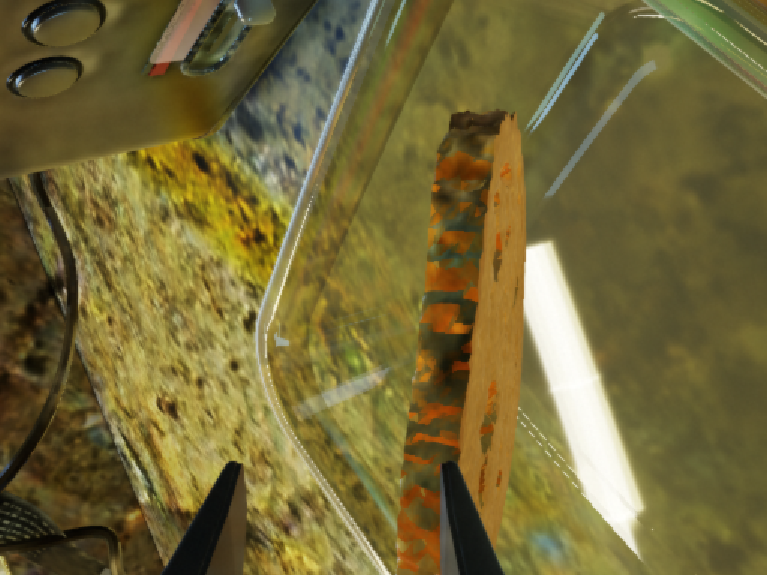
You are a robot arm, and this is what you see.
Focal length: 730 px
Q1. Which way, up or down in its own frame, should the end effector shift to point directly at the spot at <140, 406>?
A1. To aim directly at the spot at <140, 406>, the end effector must shift, in its own frame, down.

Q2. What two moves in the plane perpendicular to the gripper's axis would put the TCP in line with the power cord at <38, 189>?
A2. To line the gripper up with the power cord at <38, 189> in its own frame, it should move 0.224 meters left and 0.054 meters down.

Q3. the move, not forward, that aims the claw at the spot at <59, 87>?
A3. The alignment correction needed for the spot at <59, 87> in the tool frame is 0.073 meters left and 0.061 meters up.

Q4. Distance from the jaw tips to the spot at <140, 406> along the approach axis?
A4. The along-axis distance from the fingertips to the spot at <140, 406> works out to 0.308 meters.

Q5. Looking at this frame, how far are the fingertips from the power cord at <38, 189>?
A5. Measured at the fingertips, my distance to the power cord at <38, 189> is 0.432 meters.

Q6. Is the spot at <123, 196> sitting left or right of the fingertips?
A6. The lateral correction needed for the spot at <123, 196> is to the left.

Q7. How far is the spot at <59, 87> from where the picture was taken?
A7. The distance from the camera to the spot at <59, 87> comes out to 0.184 meters.

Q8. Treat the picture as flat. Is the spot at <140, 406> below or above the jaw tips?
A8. The spot at <140, 406> appears above the jaw tips in the picture.

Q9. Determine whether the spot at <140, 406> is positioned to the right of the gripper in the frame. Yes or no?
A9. No.

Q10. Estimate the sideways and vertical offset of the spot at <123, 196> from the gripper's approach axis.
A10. In the gripper's own frame, pointing the fingers straight at the spot at <123, 196> calls for a shift of 0.136 meters left and 0.031 meters down.

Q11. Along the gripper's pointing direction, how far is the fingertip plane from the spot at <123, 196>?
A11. Counting only the direction the gripper points, the spot at <123, 196> is ahead of the jaw tips by 0.279 meters.

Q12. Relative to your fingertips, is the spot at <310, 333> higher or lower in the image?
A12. In the image, the spot at <310, 333> appears higher than the fingertips.

